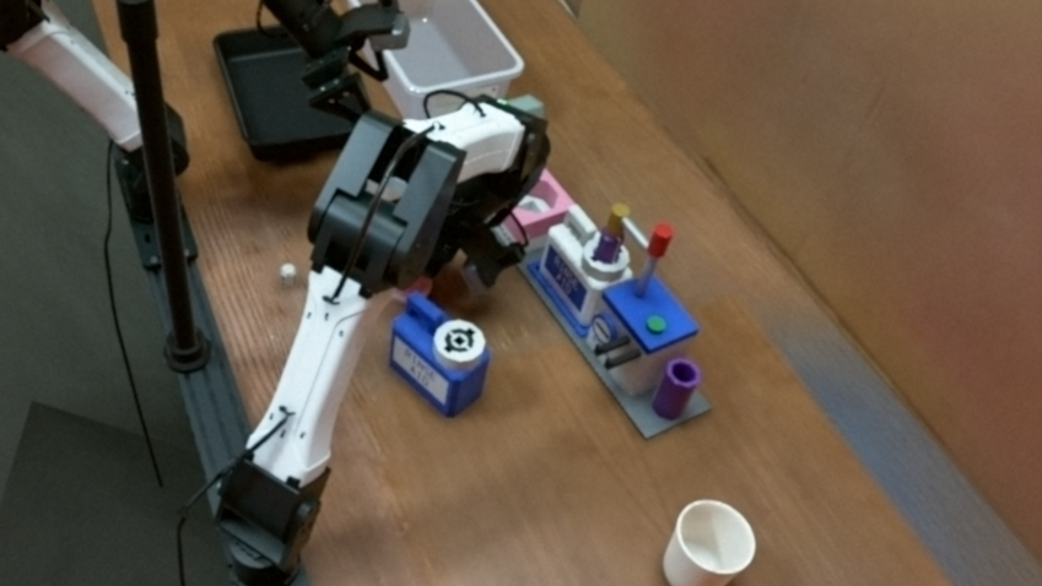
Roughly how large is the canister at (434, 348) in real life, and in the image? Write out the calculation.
True span ≈ 13.0 cm
Endpoints: (398, 315), (482, 391)
Span in the image = √((482 − 398)² + (391 − 315)²) = 113 px
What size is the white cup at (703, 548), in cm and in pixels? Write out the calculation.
True span ≈ 10.0 cm
Endpoints: (670, 582), (738, 514)
Span in the image = √((738 − 670)² + (582 − 514)²) = 96 px
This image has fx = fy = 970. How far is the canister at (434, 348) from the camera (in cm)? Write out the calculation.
Depth = focal length × true span ÷ span in the image = 970 × 13.0 ÷ 113 = 111.6 cm
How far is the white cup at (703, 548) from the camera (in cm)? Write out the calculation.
Depth = focal length × true span ÷ span in the image = 970 × 10.0 ÷ 96 = 101.0 cm
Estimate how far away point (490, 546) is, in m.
1.00
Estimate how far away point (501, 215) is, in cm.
106.8
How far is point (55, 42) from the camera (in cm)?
100.8
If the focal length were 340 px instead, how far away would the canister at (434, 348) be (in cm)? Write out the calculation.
Depth = focal length × true span ÷ span in the image = 340 × 13.0 ÷ 113 = 39.1 cm
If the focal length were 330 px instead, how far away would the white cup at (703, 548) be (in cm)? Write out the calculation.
Depth = focal length × true span ÷ span in the image = 330 × 10.0 ÷ 96 = 34.4 cm
